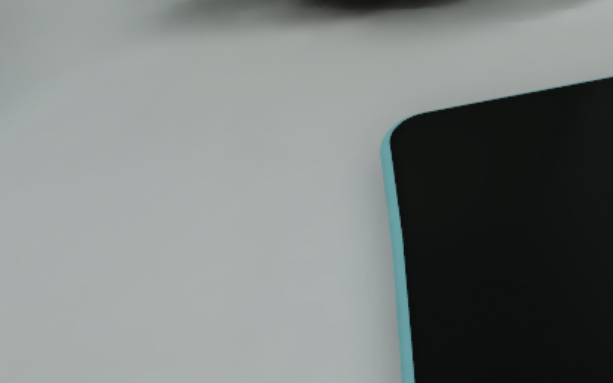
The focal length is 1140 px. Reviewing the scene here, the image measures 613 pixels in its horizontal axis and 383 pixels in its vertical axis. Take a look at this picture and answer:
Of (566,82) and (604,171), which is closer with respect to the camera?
(604,171)

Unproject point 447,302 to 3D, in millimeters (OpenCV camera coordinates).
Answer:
(25, 20, 201)

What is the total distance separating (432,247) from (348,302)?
0.068 feet

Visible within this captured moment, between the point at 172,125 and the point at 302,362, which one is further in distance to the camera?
the point at 172,125

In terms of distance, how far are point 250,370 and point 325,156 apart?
0.216 feet

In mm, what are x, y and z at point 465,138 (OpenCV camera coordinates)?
(33, -11, 238)

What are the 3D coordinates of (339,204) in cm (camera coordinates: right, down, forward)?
(0.7, 0.3, 24.6)

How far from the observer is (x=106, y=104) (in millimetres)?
300

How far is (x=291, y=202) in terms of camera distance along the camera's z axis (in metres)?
0.250

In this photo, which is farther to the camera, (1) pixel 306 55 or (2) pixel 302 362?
(1) pixel 306 55

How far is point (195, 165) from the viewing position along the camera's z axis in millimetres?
269

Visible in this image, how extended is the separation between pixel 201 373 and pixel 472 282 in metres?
0.054

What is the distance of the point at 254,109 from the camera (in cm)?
28.3

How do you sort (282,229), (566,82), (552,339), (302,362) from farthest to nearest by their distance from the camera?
(566,82)
(282,229)
(302,362)
(552,339)

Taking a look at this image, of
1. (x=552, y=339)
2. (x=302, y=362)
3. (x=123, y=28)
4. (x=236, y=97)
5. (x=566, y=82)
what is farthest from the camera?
(x=123, y=28)

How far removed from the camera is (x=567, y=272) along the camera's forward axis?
200 millimetres

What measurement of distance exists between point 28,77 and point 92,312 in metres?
0.107

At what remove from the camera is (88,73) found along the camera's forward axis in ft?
1.033

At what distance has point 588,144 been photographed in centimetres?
22.8

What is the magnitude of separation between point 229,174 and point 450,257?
2.81 inches

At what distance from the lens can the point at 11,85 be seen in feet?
1.044

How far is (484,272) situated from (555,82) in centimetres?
7.8

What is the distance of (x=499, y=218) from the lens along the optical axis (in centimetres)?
21.6
